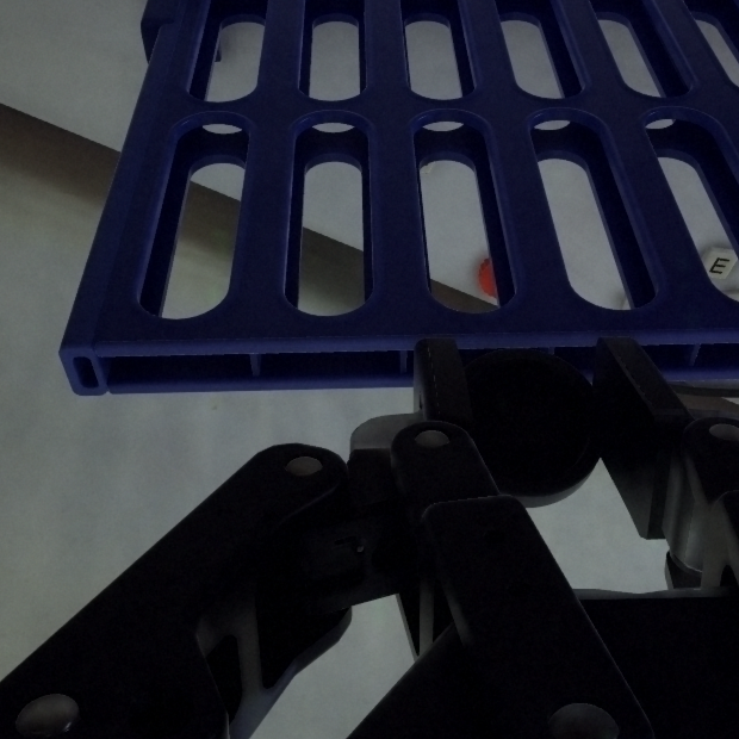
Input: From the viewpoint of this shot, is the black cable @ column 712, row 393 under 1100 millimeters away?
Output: yes
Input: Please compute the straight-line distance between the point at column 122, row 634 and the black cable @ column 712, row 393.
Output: approximately 555 millimeters
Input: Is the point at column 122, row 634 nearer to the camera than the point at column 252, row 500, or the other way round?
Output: the point at column 122, row 634
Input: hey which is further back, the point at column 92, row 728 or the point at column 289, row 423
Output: the point at column 289, row 423
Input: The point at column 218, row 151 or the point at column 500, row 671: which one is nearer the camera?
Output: the point at column 500, row 671
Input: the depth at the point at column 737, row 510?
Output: approximately 102 millimeters
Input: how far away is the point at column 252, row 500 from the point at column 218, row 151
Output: approximately 185 millimeters
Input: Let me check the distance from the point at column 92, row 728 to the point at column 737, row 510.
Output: approximately 72 millimeters
